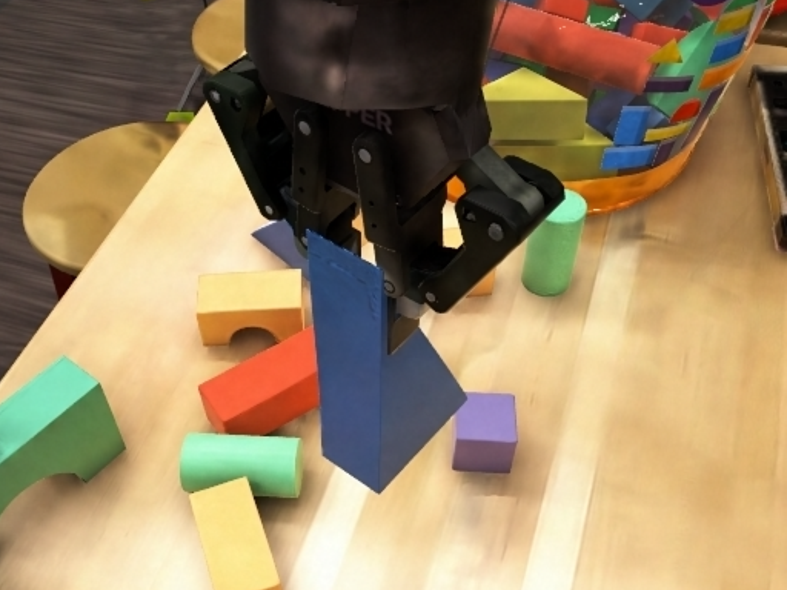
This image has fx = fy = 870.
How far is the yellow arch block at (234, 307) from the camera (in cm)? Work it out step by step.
Actual size ≈ 7.7 cm
Edges: (196, 310), (304, 304)
Size in pixels = √((304 − 196)² + (310 − 304)²) = 108 px
Depth = focal length × actual size / size in pixels = 870 × 7.7 / 108 = 62.0 cm
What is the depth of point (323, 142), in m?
0.287
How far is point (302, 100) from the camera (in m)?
0.287
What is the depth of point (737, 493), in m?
0.539
